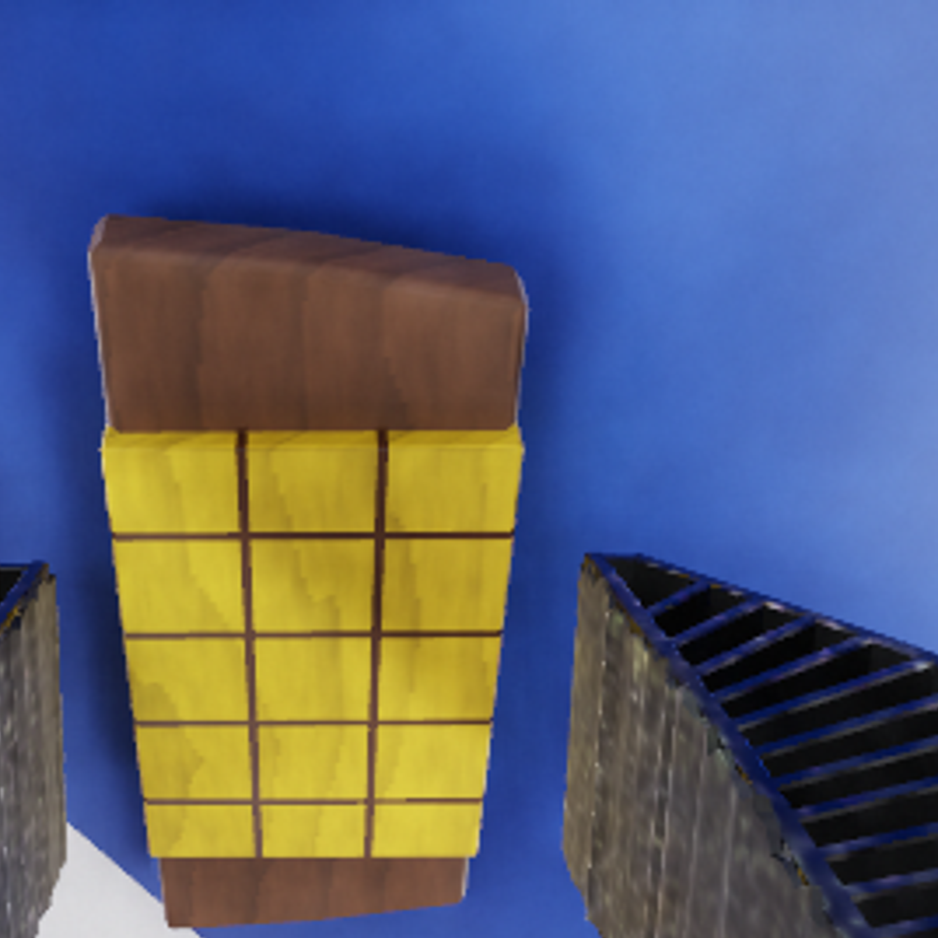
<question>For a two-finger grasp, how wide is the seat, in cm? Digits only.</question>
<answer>3.0</answer>
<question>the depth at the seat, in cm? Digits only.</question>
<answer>9.5</answer>
